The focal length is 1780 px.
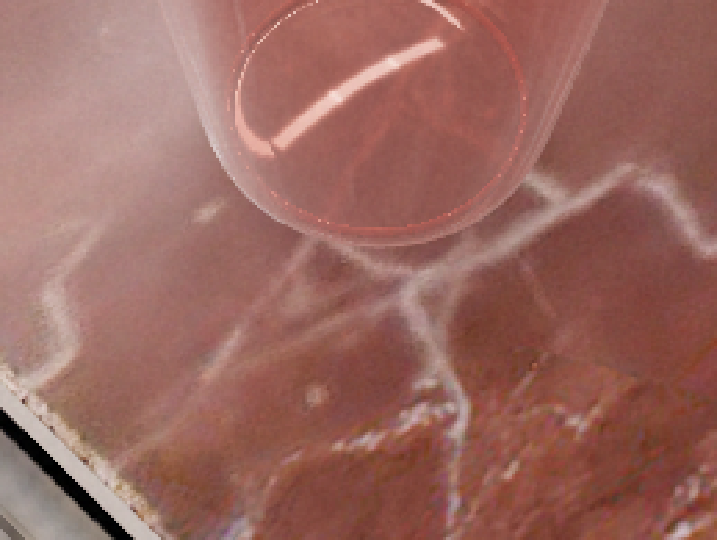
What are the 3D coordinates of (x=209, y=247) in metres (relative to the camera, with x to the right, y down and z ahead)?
(-0.024, -0.004, 0.290)

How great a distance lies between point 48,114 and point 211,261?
0.132 ft

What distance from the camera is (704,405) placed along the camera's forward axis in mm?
278

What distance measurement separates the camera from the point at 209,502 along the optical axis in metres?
0.270

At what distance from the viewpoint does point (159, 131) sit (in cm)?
30.0

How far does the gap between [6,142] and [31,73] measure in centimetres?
1.4

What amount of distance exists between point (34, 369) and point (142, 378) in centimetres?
1.7

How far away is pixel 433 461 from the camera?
27.4 centimetres

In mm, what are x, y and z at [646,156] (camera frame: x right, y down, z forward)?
(48, -19, 298)

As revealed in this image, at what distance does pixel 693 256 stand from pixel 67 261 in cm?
10.1

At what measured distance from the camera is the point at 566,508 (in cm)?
27.0

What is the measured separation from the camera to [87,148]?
0.978 feet

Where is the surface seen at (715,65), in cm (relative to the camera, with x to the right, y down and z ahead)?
(6.1, -3.5, 30.6)

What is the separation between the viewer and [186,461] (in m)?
0.273

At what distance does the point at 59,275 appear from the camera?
28.7 centimetres

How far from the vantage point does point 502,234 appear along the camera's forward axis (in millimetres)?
291
